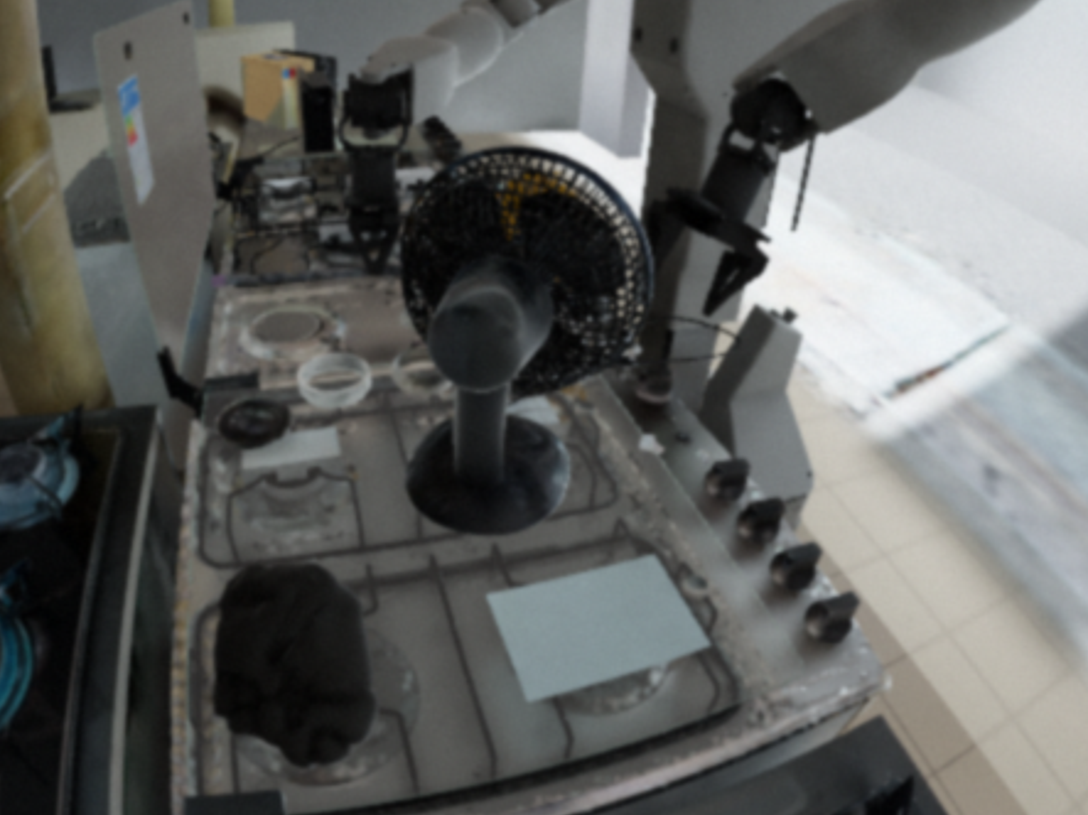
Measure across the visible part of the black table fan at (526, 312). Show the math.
Real span ≈ 28.8 cm
Edges: (526, 147), (526, 529)
Span in pixels = 529 - 147 = 382 px
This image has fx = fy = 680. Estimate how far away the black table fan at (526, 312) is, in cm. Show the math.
Distance = focal length * real span / span in pixels = 680 * 28.8 / 382 = 51.3 cm
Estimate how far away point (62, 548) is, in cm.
52.6
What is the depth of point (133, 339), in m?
1.41
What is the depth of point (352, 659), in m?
0.38
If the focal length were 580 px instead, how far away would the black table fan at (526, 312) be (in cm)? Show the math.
Distance = focal length * real span / span in pixels = 580 * 28.8 / 382 = 43.7 cm
